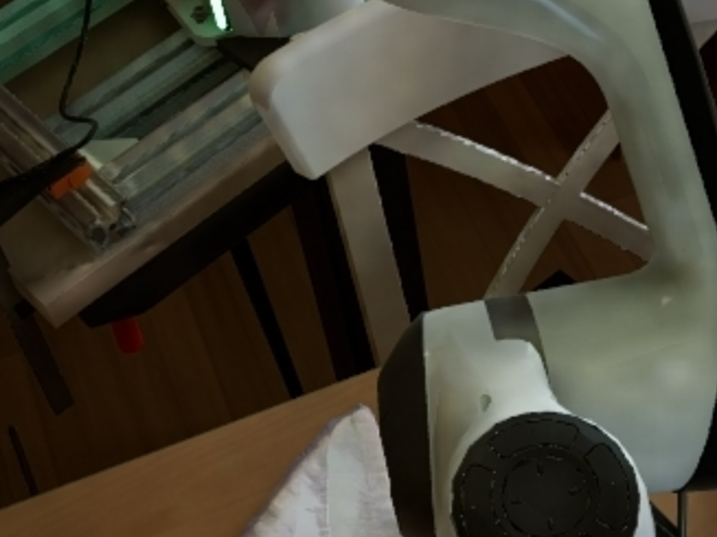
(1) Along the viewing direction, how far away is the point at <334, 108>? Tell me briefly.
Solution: It's about 995mm away.
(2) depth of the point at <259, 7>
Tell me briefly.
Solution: Roughly 1142mm.
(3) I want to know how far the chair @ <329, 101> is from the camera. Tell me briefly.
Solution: The depth is 990mm.
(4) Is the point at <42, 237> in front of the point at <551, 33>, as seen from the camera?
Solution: no
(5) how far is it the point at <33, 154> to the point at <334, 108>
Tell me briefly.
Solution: approx 264mm
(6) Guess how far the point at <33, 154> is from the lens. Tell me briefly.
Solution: 1127mm.
